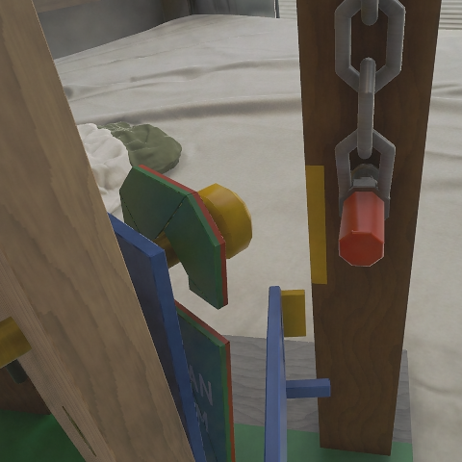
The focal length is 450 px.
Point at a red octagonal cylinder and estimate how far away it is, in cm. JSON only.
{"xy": [368, 231], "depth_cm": 10.7}
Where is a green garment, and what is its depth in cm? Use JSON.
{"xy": [155, 152], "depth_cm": 52.6}
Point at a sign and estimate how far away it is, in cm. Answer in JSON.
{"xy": [146, 191], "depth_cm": 13.3}
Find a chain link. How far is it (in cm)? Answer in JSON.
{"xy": [394, 10], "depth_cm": 9.5}
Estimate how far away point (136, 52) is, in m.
1.026
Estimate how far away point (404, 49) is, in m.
0.117
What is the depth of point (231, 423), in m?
0.153
